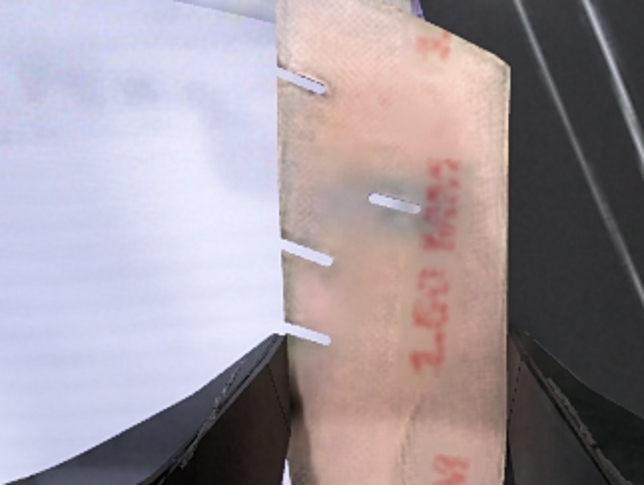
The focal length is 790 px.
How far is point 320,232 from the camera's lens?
147mm

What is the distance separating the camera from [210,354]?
0.204 meters

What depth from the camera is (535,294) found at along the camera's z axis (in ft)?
0.672

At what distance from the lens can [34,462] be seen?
0.684 feet

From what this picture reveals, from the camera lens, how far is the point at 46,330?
0.689ft

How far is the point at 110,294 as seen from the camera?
0.208m

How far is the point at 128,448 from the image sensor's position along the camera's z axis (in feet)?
0.300

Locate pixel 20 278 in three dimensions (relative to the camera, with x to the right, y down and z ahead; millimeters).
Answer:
(-75, 10, 212)

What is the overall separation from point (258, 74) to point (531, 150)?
0.240 feet

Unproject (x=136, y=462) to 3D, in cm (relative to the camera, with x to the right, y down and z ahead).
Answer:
(-2.0, 2.4, 8.6)

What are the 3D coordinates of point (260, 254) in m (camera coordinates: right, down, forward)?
(-0.015, 0.003, 0.203)

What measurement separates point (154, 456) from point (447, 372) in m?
0.068

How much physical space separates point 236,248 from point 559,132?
9.0 cm

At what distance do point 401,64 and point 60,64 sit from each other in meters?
0.105

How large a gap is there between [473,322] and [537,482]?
0.121 ft

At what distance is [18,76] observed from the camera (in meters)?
0.215

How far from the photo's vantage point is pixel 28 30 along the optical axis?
0.215 metres

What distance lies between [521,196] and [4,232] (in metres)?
0.133
